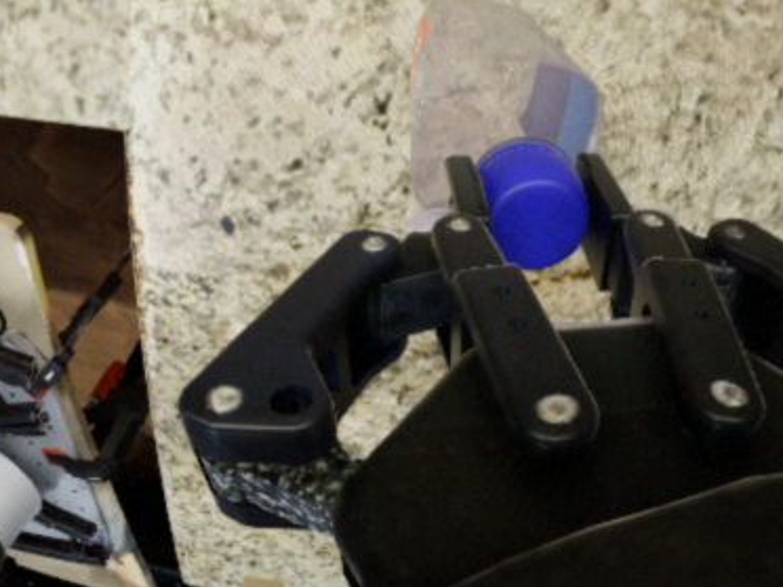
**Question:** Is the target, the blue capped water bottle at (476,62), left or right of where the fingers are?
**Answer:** It's left for the blue capped water bottle at (476,62).

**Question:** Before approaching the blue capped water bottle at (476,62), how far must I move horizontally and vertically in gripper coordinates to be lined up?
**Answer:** In gripper coordinates, pointing the fingers straight at the blue capped water bottle at (476,62) calls for a shift of 0.012m left and 0.030m up.

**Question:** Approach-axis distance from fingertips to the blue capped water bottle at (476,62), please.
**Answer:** Estimated 0.025m.

